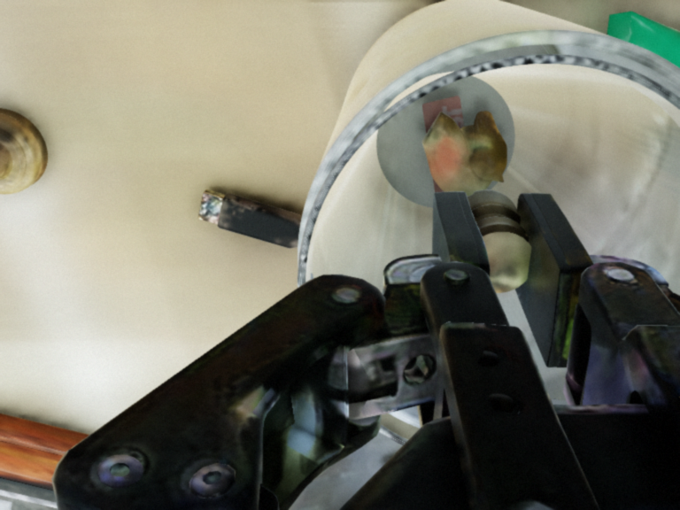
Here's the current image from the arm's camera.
Query: From where this photo was taken, how far away is the black usb cable @ column 214, row 204? (in millimeters)
Result: Roughly 283 mm from the viewpoint.
Query: Work out how far pixel column 258, row 262 is from the camera's viewpoint. (in millimeters)
Result: That's 300 mm.
Query: Would you say pixel column 364, row 87 is behind pixel column 473, row 289, depth-wise, from the camera's view?
Result: yes
